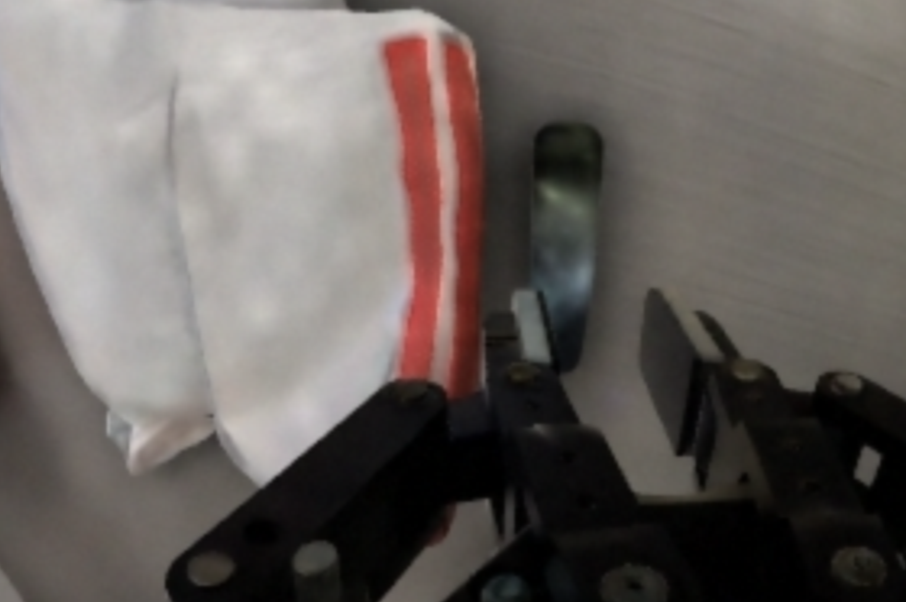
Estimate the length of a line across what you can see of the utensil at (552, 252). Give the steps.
Real span: about 1.8 cm
Opposite edges: (530, 252), (594, 252)
Span in the image = 594 - 530 = 64 px
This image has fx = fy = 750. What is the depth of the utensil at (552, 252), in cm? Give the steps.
Distance from the camera = focal length * real span / span in the image = 750 * 1.8 / 64 = 21.1 cm
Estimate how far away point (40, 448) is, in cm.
30.0
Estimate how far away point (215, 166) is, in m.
0.195
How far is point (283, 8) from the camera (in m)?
0.192
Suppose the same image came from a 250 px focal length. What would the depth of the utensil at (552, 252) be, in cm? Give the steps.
Distance from the camera = focal length * real span / span in the image = 250 * 1.8 / 64 = 7.0 cm
